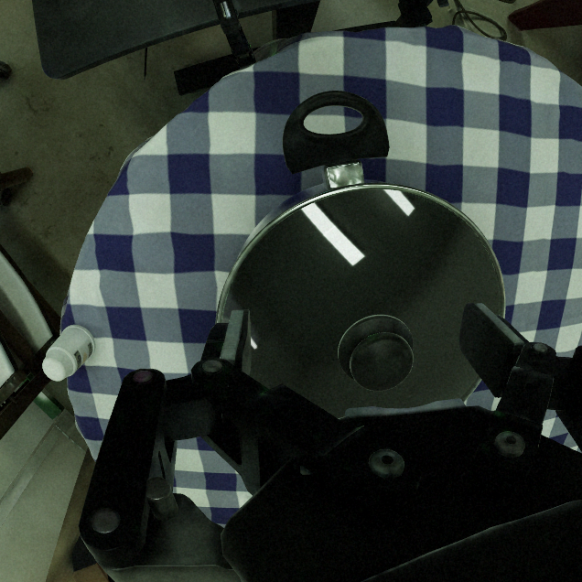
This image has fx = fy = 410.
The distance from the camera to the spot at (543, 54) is 98.4 cm.
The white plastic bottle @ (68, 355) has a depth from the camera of 38.7 cm.
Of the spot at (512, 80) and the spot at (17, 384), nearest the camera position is the spot at (512, 80).
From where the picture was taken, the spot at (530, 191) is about 39.8 cm away.
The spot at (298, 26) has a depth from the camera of 62.2 cm.
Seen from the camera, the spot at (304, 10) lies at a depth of 54.0 cm.
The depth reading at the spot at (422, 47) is 34.2 cm.
